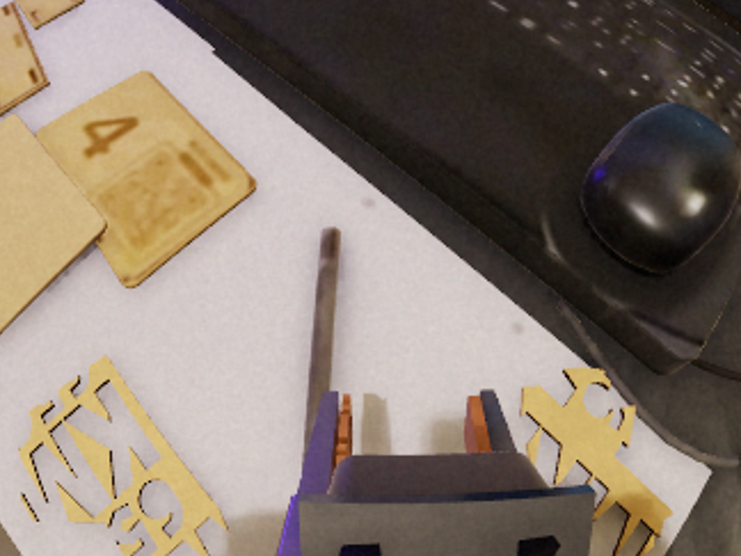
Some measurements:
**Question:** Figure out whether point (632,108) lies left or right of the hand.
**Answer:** right

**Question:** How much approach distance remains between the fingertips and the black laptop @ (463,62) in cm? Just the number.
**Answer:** 15.8

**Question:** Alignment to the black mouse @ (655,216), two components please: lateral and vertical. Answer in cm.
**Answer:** right: 8.9, up: 3.1

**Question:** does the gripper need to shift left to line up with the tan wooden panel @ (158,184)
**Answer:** Yes.

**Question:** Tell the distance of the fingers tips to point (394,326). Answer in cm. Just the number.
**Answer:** 7.1

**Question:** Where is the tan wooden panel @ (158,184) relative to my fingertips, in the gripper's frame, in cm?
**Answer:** left: 10.2, up: 2.9, forward: 10.8

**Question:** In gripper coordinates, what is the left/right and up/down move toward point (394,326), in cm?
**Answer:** left: 0.3, down: 1.5

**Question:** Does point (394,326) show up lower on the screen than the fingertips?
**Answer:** No.

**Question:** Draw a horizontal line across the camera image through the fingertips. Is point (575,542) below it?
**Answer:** Yes.

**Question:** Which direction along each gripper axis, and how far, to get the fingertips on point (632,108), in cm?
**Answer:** right: 11.3, up: 5.5, forward: 14.8

